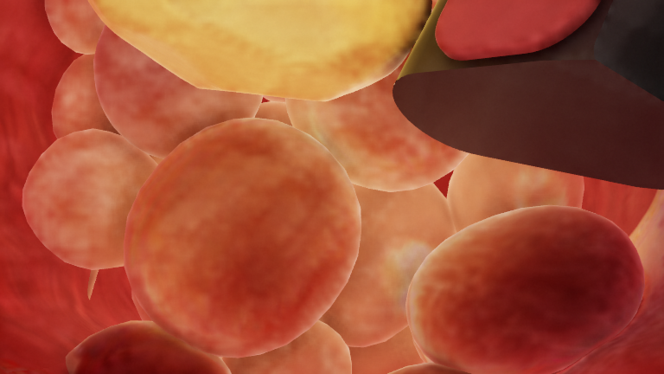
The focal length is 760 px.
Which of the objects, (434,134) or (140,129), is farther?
(140,129)

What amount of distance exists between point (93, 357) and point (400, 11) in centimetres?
12.4

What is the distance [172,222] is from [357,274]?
72 millimetres

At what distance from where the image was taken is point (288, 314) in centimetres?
19.6

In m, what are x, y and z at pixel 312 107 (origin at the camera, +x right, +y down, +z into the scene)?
(-0.005, -0.022, 0.212)

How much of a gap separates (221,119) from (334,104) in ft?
0.116

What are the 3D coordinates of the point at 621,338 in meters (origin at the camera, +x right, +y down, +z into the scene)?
(0.078, 0.041, 0.205)

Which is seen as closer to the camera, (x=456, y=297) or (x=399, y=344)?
(x=456, y=297)

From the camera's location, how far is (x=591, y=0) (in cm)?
10.7

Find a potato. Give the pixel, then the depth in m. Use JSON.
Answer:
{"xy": [268, 257], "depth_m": 0.188}

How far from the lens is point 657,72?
0.106 meters

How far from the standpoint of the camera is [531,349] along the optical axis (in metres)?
0.206

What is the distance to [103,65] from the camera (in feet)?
0.727

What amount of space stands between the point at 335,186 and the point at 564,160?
80 mm

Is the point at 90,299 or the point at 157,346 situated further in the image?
the point at 90,299

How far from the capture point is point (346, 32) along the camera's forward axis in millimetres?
126

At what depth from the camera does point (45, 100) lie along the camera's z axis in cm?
28.3

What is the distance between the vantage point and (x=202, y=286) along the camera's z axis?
0.188 meters
